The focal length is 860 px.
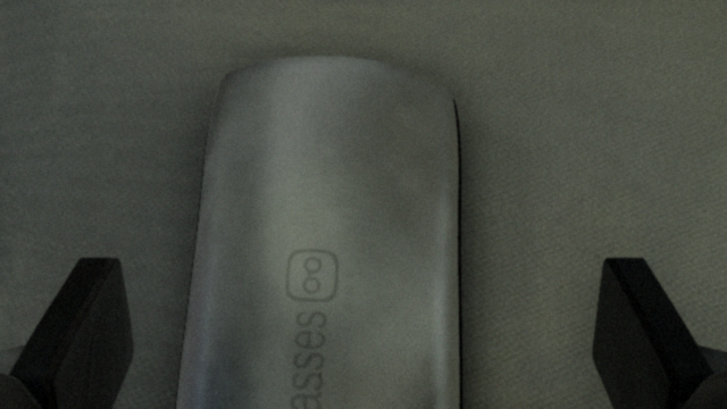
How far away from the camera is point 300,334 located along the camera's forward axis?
0.585 feet

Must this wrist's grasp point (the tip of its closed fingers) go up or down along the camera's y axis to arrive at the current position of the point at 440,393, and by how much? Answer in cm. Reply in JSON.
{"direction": "down", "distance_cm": 2.6}

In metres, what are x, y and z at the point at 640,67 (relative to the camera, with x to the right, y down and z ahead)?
(0.078, -0.039, 0.243)

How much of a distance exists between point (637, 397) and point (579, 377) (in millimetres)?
71

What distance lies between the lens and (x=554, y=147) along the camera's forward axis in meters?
0.229

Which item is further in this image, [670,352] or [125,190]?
[125,190]

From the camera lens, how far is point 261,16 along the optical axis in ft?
0.825

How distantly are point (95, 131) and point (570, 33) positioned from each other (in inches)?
5.46

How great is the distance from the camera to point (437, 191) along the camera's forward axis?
19.5 centimetres

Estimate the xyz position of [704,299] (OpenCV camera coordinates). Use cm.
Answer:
(8.3, 2.3, 21.0)

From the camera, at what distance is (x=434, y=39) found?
0.245 metres

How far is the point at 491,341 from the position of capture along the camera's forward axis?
0.207 meters

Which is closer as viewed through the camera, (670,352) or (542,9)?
(670,352)

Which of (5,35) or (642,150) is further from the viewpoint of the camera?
(5,35)

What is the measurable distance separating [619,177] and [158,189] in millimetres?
122

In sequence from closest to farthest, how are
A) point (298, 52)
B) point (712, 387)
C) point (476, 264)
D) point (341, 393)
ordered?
point (712, 387) → point (341, 393) → point (476, 264) → point (298, 52)

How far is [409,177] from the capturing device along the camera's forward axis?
0.195 metres

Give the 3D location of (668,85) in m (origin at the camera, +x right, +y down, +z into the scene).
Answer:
(0.085, -0.033, 0.240)

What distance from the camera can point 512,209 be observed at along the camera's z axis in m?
0.222

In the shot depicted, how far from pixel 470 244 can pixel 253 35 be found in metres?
0.089

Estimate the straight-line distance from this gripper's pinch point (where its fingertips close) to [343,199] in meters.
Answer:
0.026

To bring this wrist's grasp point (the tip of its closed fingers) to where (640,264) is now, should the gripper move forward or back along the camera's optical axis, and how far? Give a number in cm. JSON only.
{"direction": "back", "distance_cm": 2.1}

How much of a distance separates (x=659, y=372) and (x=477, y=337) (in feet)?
0.282

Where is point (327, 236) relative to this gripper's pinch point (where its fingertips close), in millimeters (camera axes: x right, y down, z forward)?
(-7, -6, 18)

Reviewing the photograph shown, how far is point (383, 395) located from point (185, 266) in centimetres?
7.0

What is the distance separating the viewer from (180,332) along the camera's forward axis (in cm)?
21.2

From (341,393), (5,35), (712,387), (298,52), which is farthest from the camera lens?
(5,35)
